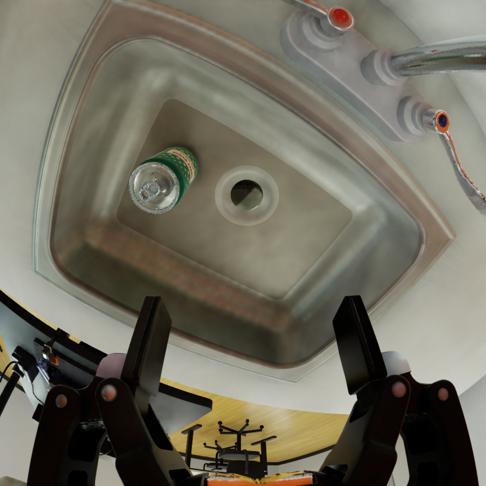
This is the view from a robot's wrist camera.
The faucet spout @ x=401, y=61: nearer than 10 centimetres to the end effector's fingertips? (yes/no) no
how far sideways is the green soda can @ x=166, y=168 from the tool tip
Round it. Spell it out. left by eight centimetres
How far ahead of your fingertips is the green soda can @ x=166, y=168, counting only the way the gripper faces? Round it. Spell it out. fourteen centimetres
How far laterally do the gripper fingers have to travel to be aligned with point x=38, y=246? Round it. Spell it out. left by twenty-seven centimetres
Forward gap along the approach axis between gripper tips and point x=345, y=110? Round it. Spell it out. fourteen centimetres
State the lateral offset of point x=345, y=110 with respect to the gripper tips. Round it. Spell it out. right by eight centimetres
